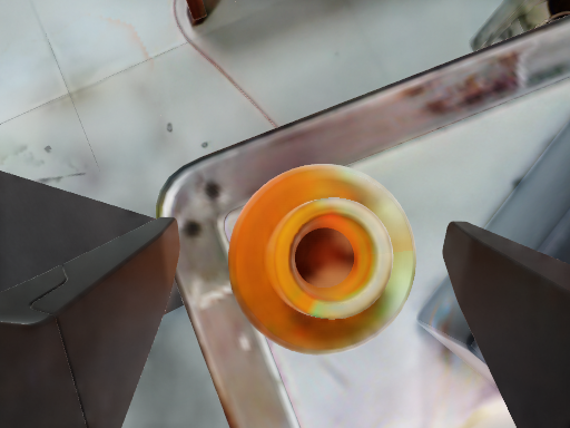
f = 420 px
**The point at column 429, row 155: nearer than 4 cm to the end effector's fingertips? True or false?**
false

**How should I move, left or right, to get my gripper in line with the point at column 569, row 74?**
right

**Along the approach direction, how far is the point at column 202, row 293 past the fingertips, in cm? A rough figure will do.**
roughly 4 cm

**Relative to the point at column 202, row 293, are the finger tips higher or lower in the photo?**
higher

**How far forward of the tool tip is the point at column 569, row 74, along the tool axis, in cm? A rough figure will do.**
roughly 9 cm

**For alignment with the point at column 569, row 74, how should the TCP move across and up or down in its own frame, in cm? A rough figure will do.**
11 cm to the right and 3 cm up

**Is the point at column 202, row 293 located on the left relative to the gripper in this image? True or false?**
true

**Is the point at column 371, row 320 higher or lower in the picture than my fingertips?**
lower

